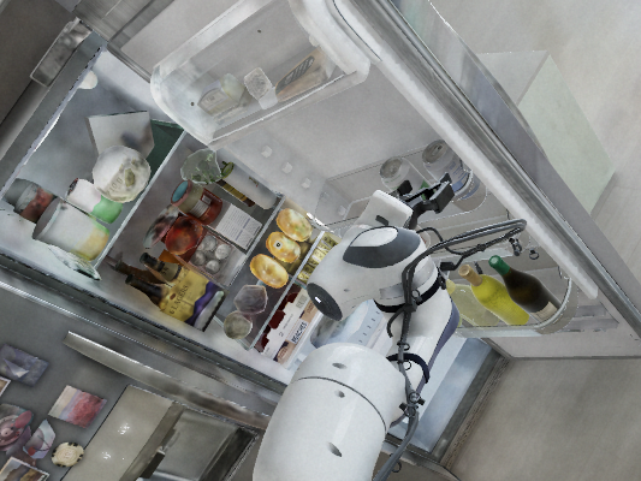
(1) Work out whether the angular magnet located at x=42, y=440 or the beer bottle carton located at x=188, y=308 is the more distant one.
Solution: the beer bottle carton
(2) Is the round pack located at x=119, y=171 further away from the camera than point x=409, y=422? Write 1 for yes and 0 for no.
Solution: 1
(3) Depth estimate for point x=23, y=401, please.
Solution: about 0.99 m
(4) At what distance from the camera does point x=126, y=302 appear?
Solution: about 1.20 m
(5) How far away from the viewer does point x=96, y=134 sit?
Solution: about 1.30 m
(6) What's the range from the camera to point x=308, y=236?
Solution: about 1.55 m
